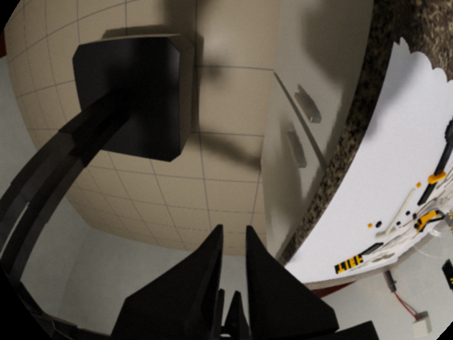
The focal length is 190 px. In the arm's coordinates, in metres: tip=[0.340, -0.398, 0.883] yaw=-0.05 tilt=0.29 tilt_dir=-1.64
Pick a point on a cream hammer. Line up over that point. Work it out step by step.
Cream hammer: at (383, 234)
Going straight down, the gripper lands at: (245, 51)
Error right in the picture ≈ 0.274 m
Error up in the picture ≈ -0.165 m
Picture right, in the arm's axes = (cos(yaw), sin(yaw)) = (cos(-0.05), sin(-0.05)) = (0.999, -0.050)
Picture up, in the arm's axes = (-sin(yaw), cos(yaw)) = (0.050, 0.999)
Move = error right * picture right + error up * picture up = 0.274 * (0.999, -0.050) + (-0.165) * (0.050, 0.999) = (0.265, -0.179) m
Target = tip + move = (0.340, -0.398) + (0.265, -0.179) = (0.605, -0.577) m
Distance to move = sqrt(0.265^2 + (-0.179)^2) = 0.320 m
Lined up before the move (within 0.02 m)? 0.320 >= 0.02, so no
